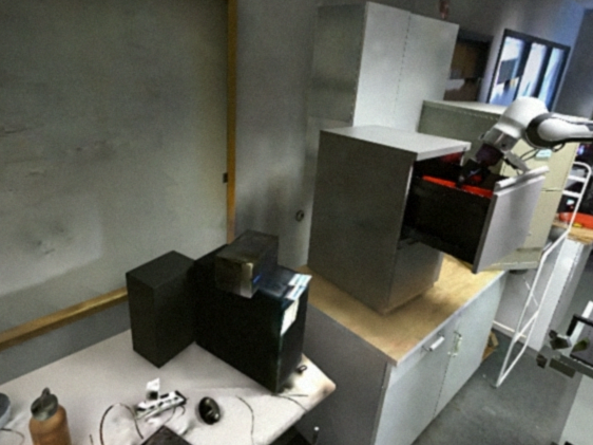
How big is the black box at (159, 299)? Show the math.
Real size ≈ 41.0 cm
Edge pixels: (159, 257), (161, 366)
Size in pixels = √((161 − 159)² + (366 − 257)²) = 109 px
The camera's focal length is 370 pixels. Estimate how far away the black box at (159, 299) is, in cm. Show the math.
Depth = focal length × real size / size in pixels = 370 × 41.0 / 109 = 139.2 cm
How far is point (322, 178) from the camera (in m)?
1.62
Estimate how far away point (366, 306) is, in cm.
154.5
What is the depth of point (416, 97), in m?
2.16
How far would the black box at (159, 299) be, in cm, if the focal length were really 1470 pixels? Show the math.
Depth = focal length × real size / size in pixels = 1470 × 41.0 / 109 = 552.9 cm
